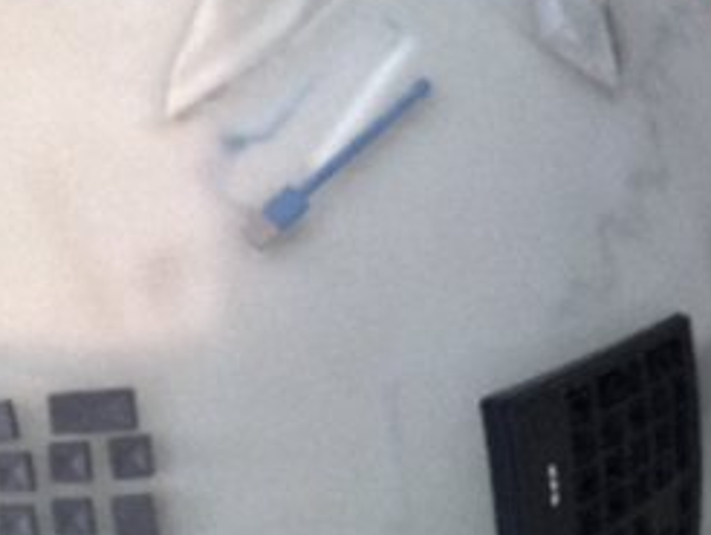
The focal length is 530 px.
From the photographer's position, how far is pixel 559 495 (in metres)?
0.206

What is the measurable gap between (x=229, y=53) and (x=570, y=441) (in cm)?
22.3

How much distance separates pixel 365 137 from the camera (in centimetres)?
22.0

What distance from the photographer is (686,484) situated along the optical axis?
24.7 cm

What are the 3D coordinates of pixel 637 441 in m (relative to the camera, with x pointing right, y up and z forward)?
(0.144, -0.081, 0.228)

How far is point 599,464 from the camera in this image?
0.709 feet

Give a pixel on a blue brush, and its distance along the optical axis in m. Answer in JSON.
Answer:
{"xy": [281, 221], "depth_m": 0.203}

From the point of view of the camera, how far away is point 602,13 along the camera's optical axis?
0.278m

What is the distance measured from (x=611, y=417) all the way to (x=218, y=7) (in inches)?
10.02

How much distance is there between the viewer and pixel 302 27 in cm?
22.6

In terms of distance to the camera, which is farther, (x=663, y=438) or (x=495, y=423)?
(x=663, y=438)

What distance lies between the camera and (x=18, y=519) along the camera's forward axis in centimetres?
15.8

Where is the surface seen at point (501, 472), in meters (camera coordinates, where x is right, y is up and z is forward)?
(0.067, -0.087, 0.213)

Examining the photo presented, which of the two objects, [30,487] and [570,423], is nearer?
[30,487]

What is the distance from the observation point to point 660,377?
245mm

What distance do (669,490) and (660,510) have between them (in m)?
0.011

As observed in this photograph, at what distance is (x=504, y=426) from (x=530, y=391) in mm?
18

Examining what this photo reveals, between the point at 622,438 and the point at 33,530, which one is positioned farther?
the point at 622,438
